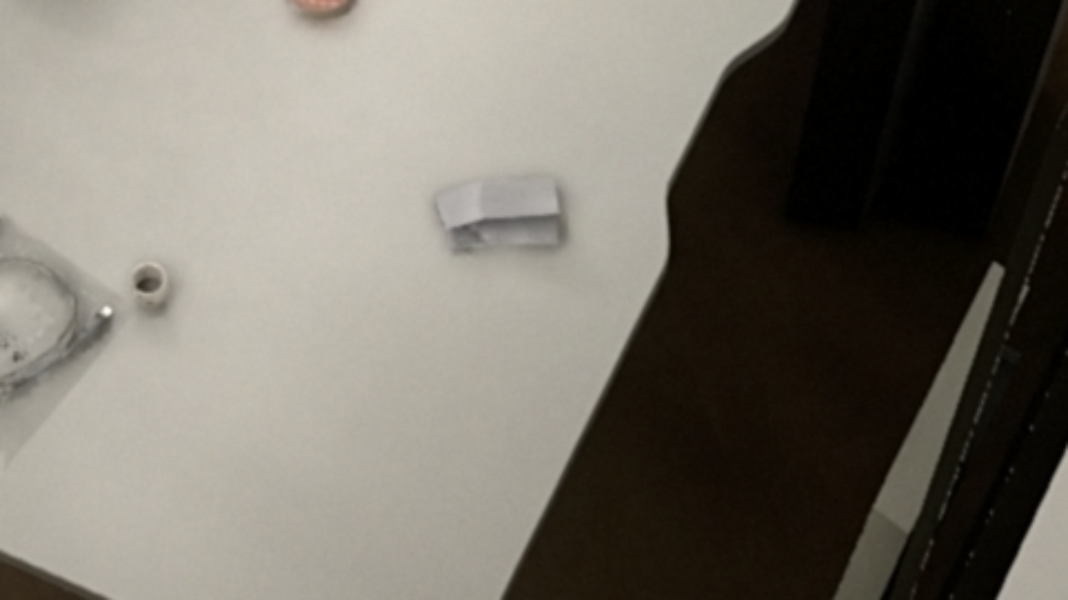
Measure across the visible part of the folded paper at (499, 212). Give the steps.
Physical size ≈ 10.1 cm
Edge pixels: (439, 216), (559, 210)
Size in the image = √((559 - 439)² + (216 - 210)²) = 120 px
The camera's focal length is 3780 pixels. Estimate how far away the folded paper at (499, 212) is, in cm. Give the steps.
Distance = focal length · physical size / size in the image = 3780 · 10.1 / 120 = 318.1 cm
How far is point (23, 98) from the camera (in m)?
3.23
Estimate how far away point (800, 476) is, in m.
3.87
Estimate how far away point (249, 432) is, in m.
3.09
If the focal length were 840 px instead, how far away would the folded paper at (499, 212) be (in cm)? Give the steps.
Distance = focal length · physical size / size in the image = 840 · 10.1 / 120 = 70.7 cm
